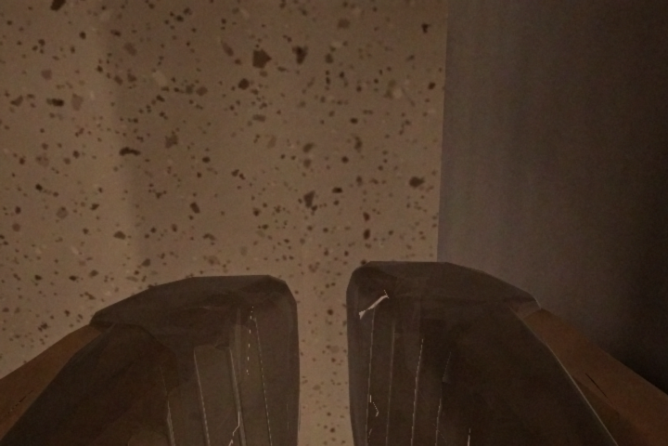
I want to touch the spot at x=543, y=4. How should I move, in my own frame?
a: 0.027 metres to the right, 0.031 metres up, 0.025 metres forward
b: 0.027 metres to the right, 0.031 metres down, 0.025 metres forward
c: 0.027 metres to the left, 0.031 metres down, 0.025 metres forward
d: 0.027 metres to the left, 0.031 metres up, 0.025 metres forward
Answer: a
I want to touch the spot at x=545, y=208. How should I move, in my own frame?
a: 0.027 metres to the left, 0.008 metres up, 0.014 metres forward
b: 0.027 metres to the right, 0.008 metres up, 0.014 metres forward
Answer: b
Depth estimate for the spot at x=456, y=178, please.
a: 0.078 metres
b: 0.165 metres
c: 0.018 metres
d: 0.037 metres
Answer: b
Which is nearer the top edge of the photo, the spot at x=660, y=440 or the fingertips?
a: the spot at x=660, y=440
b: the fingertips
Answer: b
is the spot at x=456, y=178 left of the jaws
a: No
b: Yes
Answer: a
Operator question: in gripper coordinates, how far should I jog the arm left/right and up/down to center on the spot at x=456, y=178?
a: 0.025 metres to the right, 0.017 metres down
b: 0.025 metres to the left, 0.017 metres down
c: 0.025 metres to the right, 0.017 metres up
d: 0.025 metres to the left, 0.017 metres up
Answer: a
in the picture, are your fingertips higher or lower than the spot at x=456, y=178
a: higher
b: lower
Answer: b
